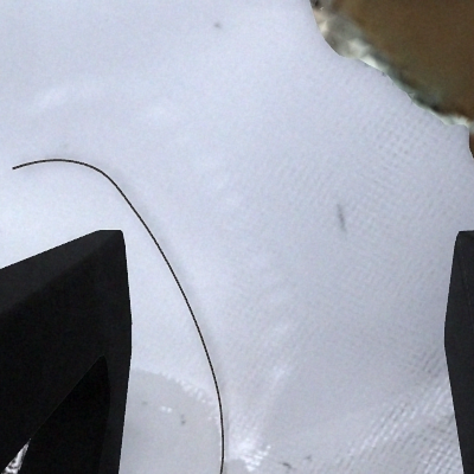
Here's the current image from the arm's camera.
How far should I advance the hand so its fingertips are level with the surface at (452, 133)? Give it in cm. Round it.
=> 8
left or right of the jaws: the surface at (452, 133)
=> right
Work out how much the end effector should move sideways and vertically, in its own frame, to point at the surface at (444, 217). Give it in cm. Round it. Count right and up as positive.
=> +3, -3
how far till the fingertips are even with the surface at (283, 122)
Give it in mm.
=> 78
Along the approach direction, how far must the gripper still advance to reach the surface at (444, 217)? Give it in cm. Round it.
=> 8
